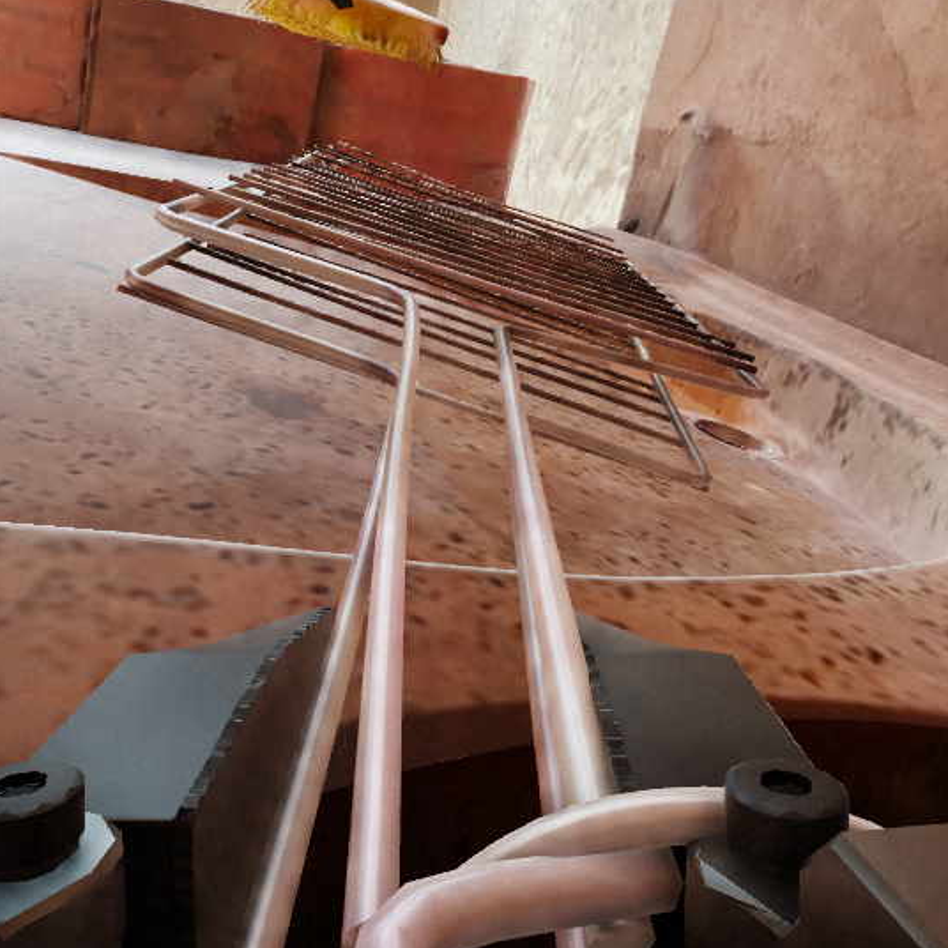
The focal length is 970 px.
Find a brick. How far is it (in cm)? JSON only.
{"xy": [209, 98], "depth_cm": 81.3}
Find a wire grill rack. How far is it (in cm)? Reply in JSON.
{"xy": [609, 863], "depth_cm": 5.1}
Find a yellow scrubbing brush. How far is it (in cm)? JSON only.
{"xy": [361, 25], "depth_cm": 55.4}
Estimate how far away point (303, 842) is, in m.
0.077
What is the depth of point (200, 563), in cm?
15.9
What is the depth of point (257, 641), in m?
0.089
